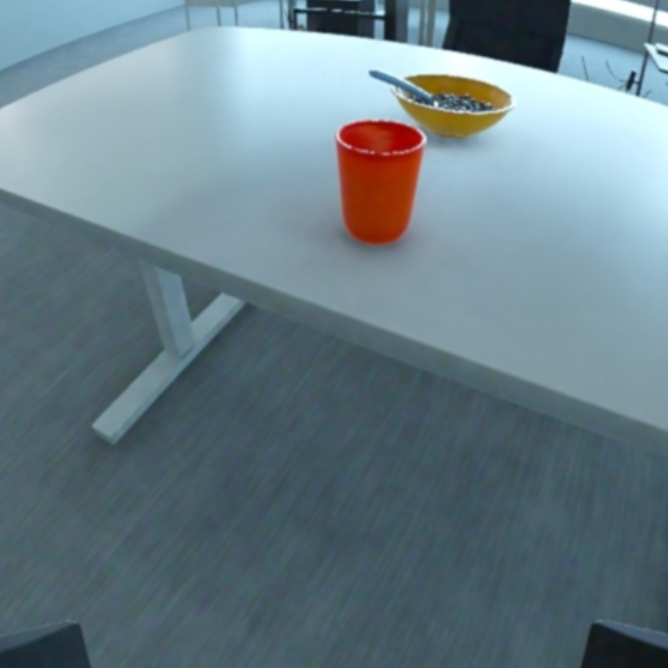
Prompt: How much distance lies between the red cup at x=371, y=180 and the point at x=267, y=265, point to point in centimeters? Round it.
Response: 10

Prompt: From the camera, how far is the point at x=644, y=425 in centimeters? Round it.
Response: 29

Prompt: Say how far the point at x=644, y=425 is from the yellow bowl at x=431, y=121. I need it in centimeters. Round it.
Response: 40

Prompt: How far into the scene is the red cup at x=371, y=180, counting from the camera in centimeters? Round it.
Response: 37

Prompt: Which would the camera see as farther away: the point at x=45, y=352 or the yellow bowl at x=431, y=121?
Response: point at x=45, y=352

